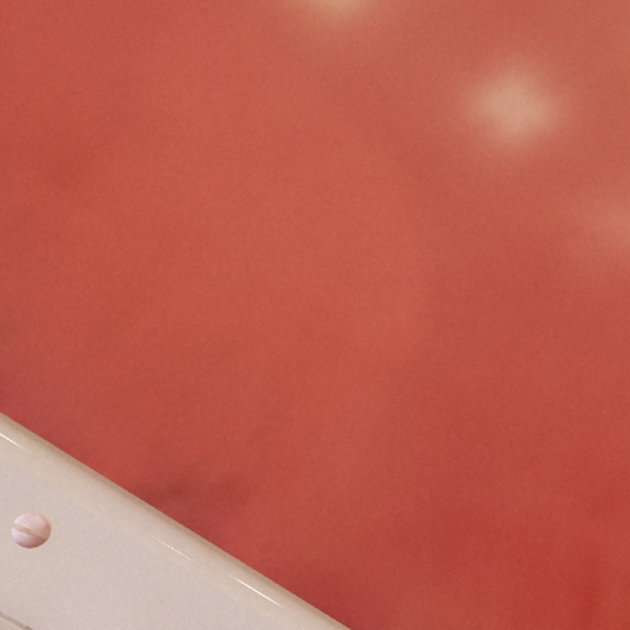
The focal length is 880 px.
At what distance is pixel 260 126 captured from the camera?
0.571ft

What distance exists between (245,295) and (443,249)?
4.3cm

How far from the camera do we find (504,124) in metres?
0.186

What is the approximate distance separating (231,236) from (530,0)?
0.082 m

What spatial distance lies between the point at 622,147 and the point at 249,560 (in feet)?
0.395

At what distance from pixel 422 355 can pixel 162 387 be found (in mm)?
54

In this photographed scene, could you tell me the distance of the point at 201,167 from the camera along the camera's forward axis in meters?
0.172

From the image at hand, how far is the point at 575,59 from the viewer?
189 mm

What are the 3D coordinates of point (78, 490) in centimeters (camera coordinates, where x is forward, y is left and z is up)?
(16.2, 4.3, -3.2)

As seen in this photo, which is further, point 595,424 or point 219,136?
point 595,424

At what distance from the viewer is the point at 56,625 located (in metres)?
0.163

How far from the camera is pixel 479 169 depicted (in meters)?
0.185

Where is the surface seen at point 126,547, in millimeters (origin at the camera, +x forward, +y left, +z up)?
(165, 35, -43)

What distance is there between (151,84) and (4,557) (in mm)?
91

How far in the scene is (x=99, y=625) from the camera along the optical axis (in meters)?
0.165

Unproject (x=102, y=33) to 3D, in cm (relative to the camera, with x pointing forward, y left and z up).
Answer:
(16.6, 4.0, 5.3)

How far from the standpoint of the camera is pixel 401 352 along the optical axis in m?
0.184

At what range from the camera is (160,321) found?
172 millimetres
